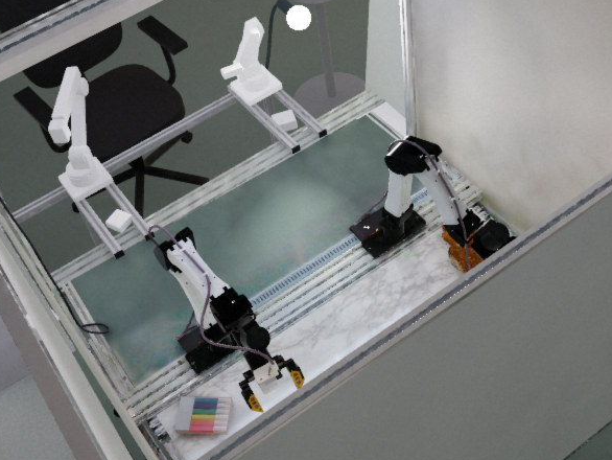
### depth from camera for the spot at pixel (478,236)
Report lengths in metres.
Somewhere near 2.33 m.

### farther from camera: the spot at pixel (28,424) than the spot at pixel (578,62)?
Yep

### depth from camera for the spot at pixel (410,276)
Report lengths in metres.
2.54 m from the camera.

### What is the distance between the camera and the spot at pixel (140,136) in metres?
About 3.50 m from the camera.

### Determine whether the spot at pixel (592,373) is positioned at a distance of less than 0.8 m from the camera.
Nope

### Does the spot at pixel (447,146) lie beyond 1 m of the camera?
Yep

